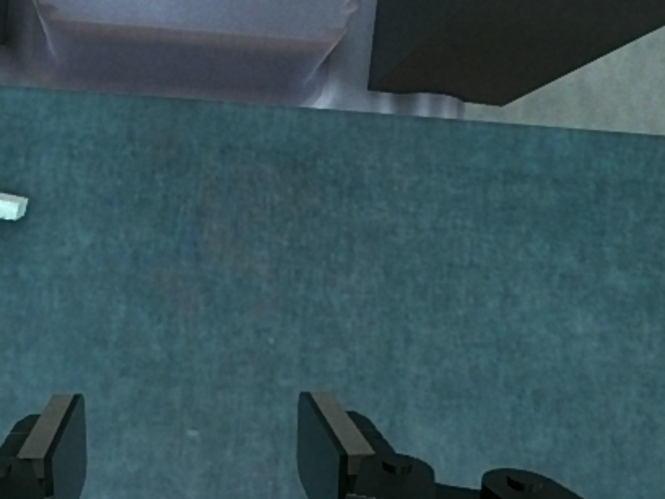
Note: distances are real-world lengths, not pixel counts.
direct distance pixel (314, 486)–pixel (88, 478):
17cm
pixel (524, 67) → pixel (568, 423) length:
37cm
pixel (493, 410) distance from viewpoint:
32cm
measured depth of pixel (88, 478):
26cm
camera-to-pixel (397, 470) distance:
11cm
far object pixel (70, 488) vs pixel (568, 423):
pixel (568, 423)
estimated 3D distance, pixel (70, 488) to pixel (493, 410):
23cm
